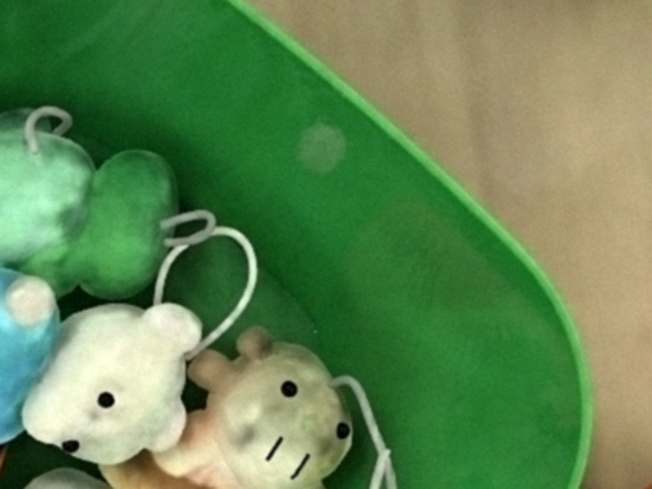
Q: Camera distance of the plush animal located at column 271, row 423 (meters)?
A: 0.239 m
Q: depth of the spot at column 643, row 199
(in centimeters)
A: 28.7 cm
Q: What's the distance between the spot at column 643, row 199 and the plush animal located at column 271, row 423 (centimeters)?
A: 11.9 cm
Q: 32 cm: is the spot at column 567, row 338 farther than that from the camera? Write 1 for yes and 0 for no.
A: 0
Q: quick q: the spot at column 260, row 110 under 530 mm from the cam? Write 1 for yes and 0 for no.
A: 1
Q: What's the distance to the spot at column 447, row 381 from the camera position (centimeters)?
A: 24.8 cm
